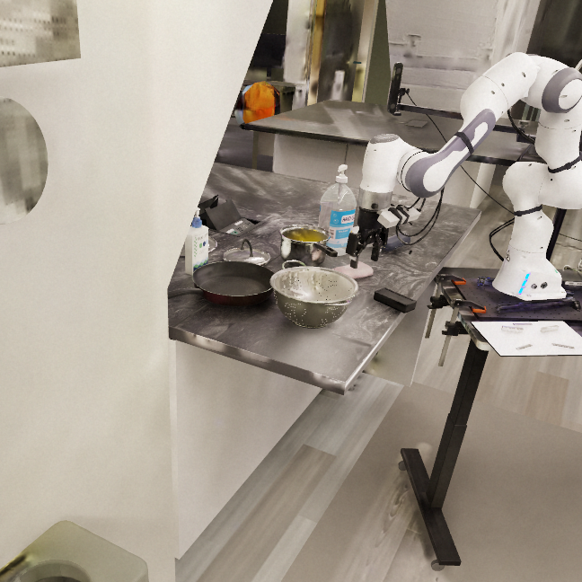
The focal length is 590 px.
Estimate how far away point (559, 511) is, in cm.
257.0
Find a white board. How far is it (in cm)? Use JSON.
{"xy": [531, 332], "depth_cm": 177.6}
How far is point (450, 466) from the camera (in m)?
2.31
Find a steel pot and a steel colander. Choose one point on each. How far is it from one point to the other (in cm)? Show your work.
Steel pot: at (313, 251), depth ~ 198.0 cm
Steel colander: at (310, 306), depth ~ 156.8 cm
Difference across the image ~ 24.4 cm
Depth difference = 198.0 - 156.8 = 41.2 cm
Distance = sqrt(difference across the image**2 + depth difference**2) = sqrt(24.4**2 + 41.2**2) = 47.9 cm
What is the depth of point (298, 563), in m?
2.29
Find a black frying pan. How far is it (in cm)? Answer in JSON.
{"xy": [254, 281], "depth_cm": 191.3}
